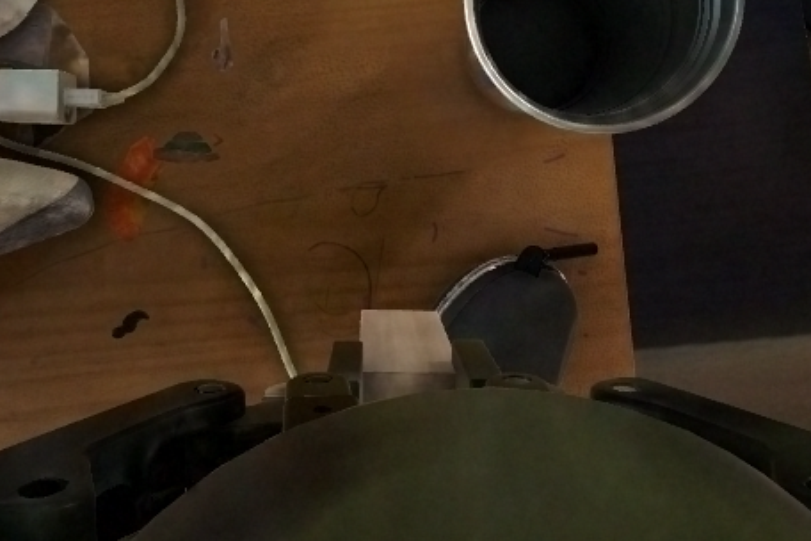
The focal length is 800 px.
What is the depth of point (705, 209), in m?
0.948
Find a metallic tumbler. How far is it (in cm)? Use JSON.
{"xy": [612, 50], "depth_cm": 38.5}
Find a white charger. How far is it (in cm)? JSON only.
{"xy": [31, 86], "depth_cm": 37.6}
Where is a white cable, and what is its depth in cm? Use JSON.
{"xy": [184, 212], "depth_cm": 40.1}
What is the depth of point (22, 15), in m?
0.392
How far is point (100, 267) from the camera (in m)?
0.405
